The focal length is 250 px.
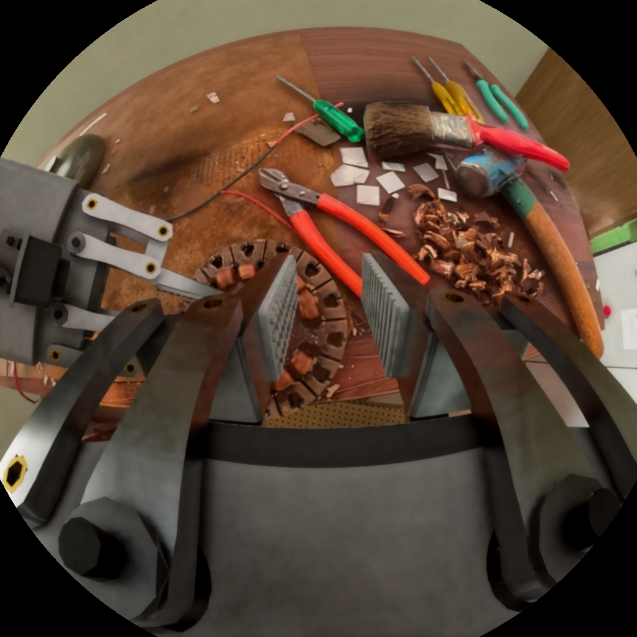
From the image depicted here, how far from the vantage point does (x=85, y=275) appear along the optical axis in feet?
0.265

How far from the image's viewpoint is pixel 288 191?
18.3cm

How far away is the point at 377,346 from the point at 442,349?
0.033 meters

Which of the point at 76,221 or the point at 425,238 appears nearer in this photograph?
the point at 76,221

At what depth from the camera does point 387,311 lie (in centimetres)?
6.4

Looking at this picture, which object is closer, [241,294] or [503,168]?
[241,294]

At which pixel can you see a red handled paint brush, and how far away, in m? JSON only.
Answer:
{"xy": [387, 137], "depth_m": 0.173}

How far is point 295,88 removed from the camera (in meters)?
0.194

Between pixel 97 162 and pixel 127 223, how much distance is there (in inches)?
12.58

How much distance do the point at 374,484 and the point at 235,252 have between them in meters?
0.175

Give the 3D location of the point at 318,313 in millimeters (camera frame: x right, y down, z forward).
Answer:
(0, -3, 158)

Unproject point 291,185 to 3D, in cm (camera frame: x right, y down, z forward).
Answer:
(-2.3, -11.1, 18.4)

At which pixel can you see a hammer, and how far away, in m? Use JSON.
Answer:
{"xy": [485, 175], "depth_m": 0.150}

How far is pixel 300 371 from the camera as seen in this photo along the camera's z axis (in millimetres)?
153

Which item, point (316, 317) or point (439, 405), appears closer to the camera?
point (439, 405)

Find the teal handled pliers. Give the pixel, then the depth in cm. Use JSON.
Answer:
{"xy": [494, 107], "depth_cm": 18.5}

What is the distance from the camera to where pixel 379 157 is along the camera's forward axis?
0.611 feet

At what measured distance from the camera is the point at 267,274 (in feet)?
0.244

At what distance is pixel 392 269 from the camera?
0.075m

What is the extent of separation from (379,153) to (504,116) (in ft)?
0.768

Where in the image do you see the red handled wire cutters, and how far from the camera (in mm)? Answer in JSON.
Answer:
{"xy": [277, 183], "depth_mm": 185}
